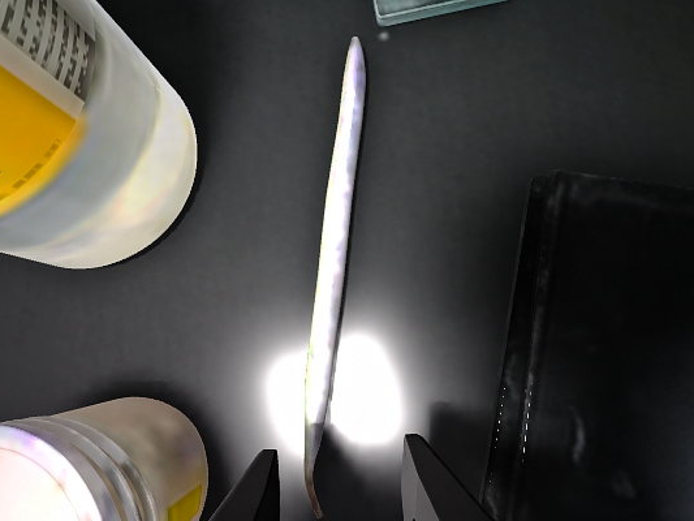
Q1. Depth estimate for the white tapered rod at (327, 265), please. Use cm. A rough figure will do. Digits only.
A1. 15

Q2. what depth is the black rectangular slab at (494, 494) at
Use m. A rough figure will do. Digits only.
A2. 0.13

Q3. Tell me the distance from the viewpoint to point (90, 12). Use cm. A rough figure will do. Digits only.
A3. 10

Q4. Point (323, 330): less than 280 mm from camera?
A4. Yes

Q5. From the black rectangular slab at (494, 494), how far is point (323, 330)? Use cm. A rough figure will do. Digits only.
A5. 5

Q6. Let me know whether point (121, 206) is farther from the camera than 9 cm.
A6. Yes

